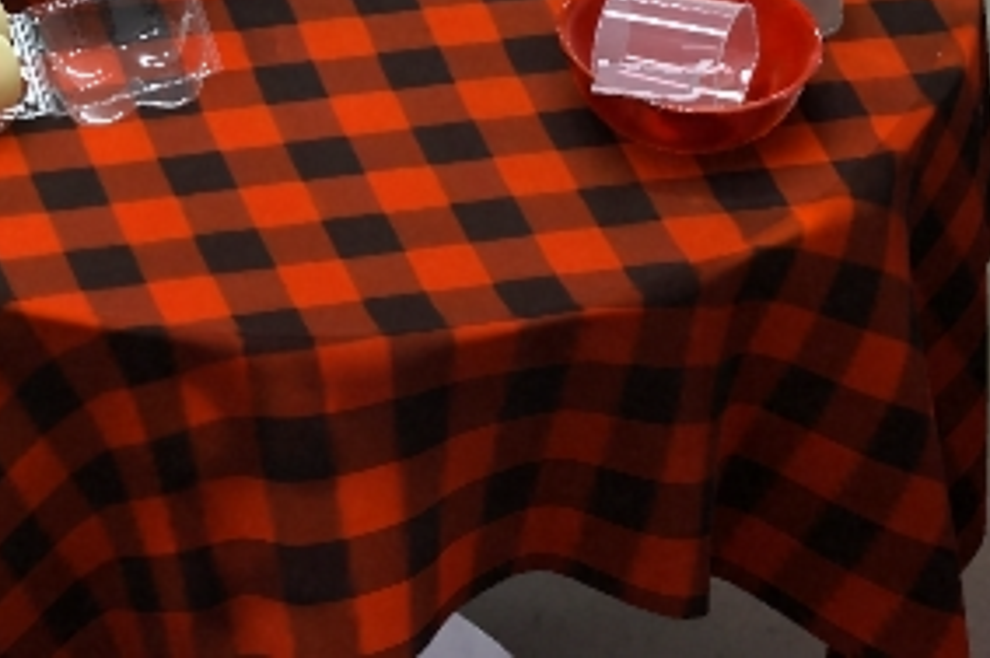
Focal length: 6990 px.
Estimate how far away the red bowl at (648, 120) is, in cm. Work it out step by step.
Real size ~ 15.6 cm
Edge pixels: (567, 56), (821, 56)
Apparent size = 821 - 567 = 254 px
Distance = focal length * real size / apparent size = 6990 * 15.6 / 254 = 429.3 cm
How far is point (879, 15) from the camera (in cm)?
439.9
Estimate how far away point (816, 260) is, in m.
4.233
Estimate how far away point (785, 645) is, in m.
5.047
